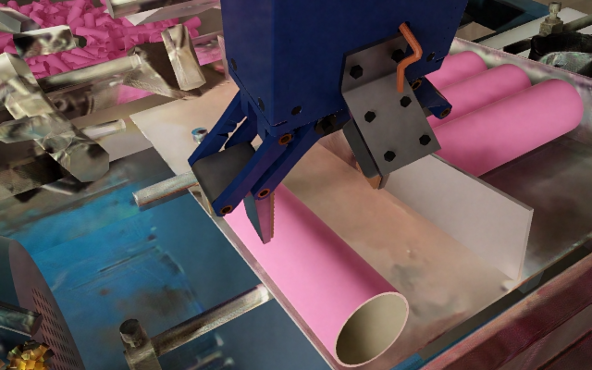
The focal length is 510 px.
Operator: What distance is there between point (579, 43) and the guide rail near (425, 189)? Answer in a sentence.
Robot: The Euclidean distance from point (579, 43) to the guide rail near (425, 189) measures 11.3 inches.
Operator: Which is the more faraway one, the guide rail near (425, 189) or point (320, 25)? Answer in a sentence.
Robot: When the guide rail near (425, 189) and point (320, 25) are compared by camera distance, the farther is the guide rail near (425, 189).
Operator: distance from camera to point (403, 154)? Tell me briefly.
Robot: The z-distance from the camera to point (403, 154) is 7.3 inches.
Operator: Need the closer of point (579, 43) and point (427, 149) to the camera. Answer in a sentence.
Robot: For point (579, 43) versus point (427, 149), closer to the camera is point (427, 149).
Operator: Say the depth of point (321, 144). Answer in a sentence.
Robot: From where the picture was taken, point (321, 144) is about 20.5 inches away.
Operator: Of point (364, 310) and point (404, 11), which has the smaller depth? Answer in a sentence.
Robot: Comparing point (364, 310) and point (404, 11), the smaller distance from the camera belongs to point (404, 11).
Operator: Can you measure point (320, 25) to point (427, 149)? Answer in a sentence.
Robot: The segment joining point (320, 25) and point (427, 149) has a length of 2.5 inches.
